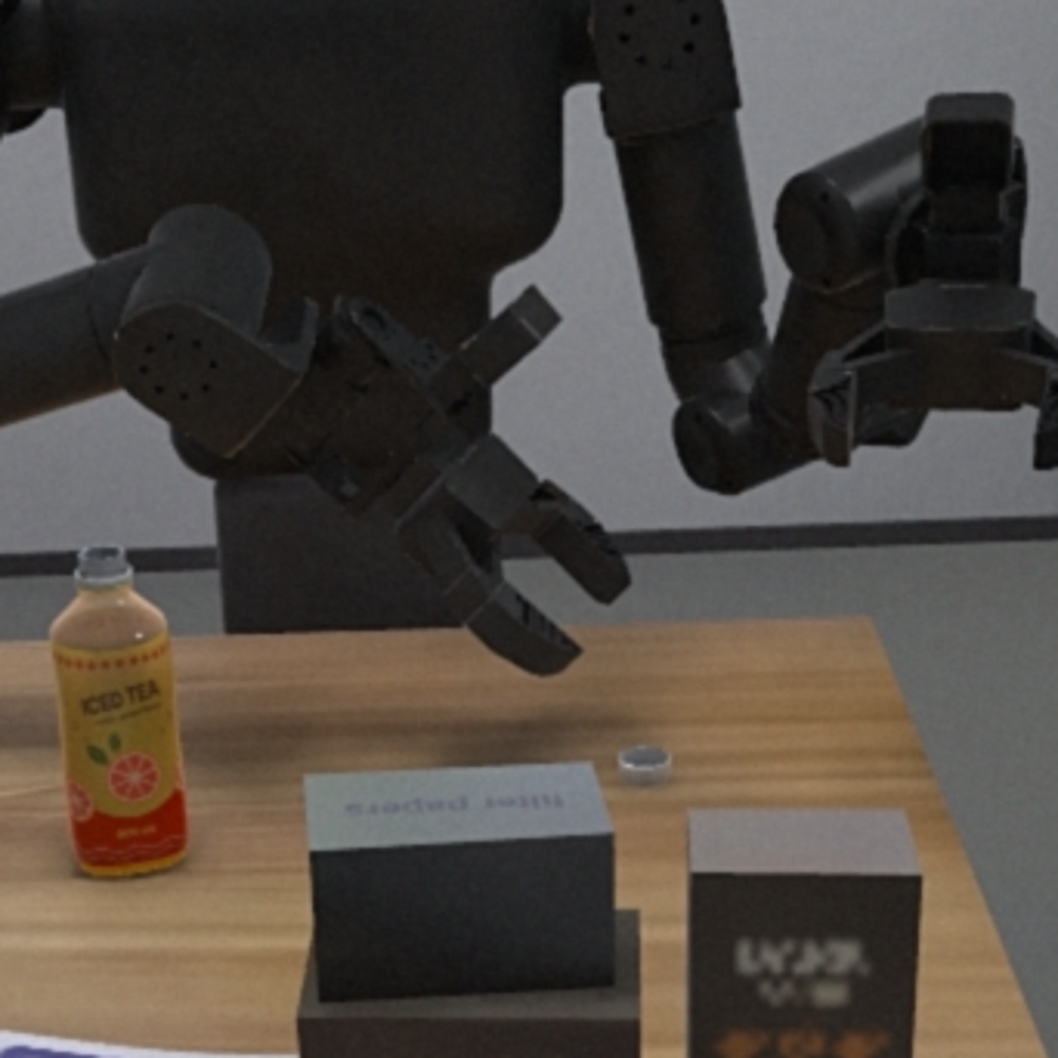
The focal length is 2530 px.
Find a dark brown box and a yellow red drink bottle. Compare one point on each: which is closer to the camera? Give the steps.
Dark brown box: at (790, 898), depth: about 108.7 cm
Yellow red drink bottle: at (143, 796), depth: about 143.4 cm
Compare the depths: 108.7 < 143.4
Closer: dark brown box
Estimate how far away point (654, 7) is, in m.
1.623
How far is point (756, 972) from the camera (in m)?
1.105
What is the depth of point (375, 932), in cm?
110.3
